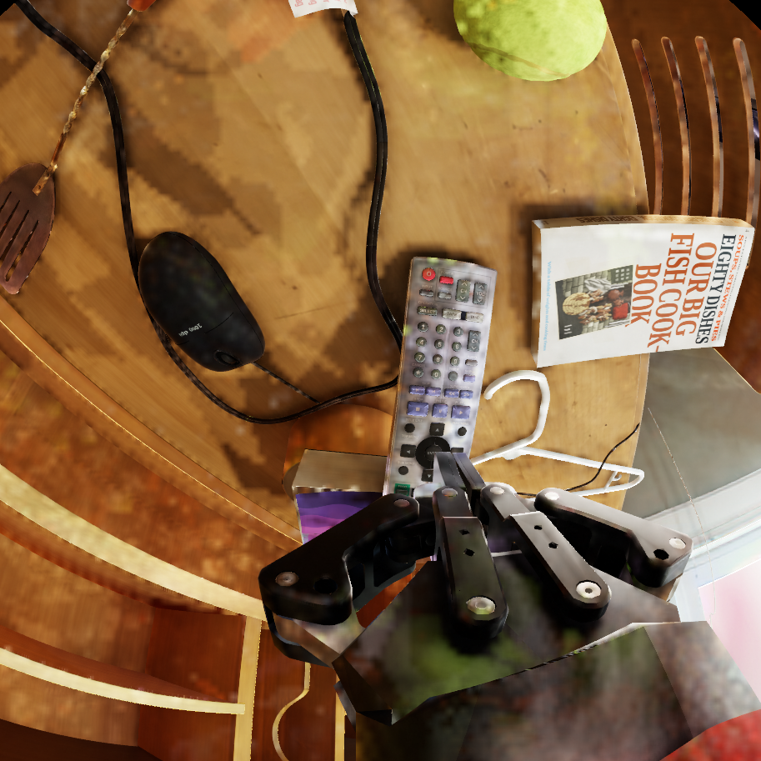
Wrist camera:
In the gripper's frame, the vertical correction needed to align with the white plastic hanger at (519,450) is 5.7cm down.
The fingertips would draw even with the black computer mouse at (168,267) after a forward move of 4.4cm.
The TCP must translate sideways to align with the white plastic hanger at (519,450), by 11.0cm to the right.
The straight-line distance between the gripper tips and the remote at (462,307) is 9.5cm.
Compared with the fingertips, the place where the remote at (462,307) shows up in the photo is higher.
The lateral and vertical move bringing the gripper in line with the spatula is 26.1cm to the left and 17.7cm up.
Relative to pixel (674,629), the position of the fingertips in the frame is higher.
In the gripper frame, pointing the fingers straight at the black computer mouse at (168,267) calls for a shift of 15.1cm to the left and 10.3cm up.
